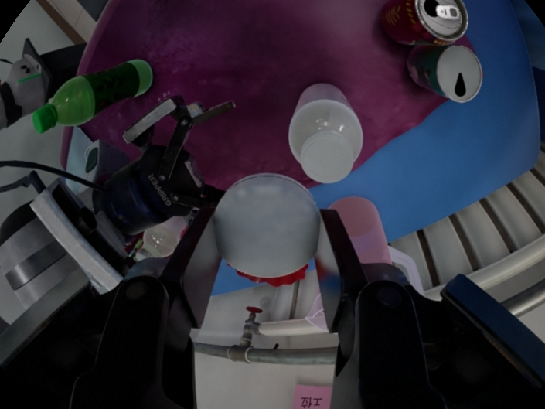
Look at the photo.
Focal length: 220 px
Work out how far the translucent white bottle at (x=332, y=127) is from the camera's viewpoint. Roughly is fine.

16 centimeters

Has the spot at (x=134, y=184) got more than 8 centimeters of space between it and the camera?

yes

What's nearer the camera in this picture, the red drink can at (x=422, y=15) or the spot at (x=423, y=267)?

the red drink can at (x=422, y=15)

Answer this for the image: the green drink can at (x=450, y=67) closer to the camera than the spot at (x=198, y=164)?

yes

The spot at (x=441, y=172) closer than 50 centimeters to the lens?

yes

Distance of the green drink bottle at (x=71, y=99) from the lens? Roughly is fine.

16 centimeters

